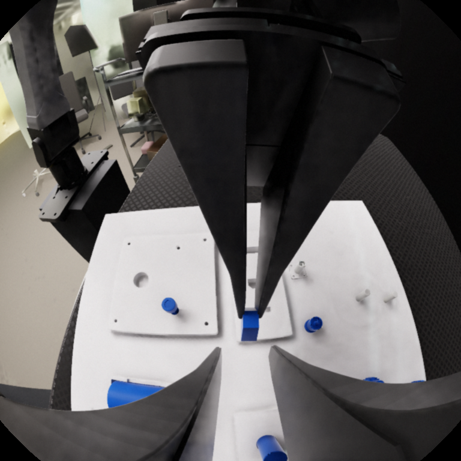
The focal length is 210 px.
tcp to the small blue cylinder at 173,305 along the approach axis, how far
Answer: roughly 58 mm
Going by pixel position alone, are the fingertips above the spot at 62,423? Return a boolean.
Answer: true
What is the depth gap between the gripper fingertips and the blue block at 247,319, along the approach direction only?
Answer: roughly 14 mm
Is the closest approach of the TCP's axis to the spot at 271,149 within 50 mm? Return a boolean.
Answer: false
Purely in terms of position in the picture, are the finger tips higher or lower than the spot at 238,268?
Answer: lower
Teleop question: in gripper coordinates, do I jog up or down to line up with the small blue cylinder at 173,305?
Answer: down
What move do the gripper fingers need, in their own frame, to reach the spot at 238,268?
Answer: left: 5 mm; up: 50 mm; forward: 8 mm
